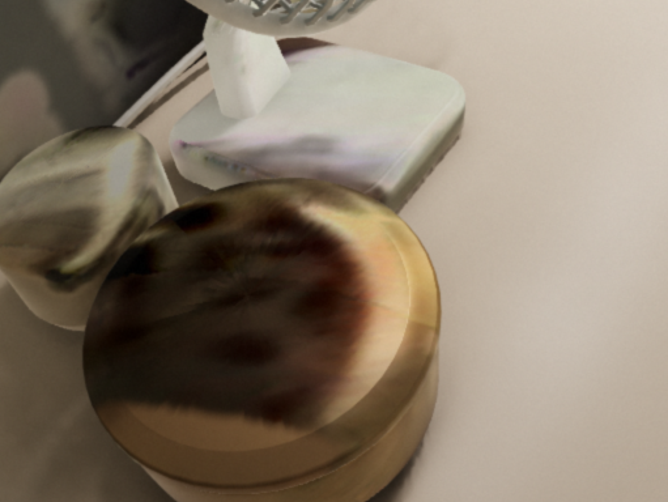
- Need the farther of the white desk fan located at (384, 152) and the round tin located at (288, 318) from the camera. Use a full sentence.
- From the camera's viewpoint, the farther of the white desk fan located at (384, 152) and the round tin located at (288, 318) is the white desk fan.
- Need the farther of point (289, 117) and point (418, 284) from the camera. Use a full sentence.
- From the camera's viewpoint, the farther of point (289, 117) and point (418, 284) is point (289, 117).
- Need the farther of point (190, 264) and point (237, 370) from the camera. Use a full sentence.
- From the camera's viewpoint, the farther of point (190, 264) and point (237, 370) is point (190, 264).
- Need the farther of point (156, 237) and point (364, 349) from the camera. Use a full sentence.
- From the camera's viewpoint, the farther of point (156, 237) and point (364, 349) is point (156, 237).
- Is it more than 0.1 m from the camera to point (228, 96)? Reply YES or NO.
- YES
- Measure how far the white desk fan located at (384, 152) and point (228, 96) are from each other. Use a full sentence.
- A string stretched from the white desk fan located at (384, 152) to point (228, 96) would measure 0.083 m.
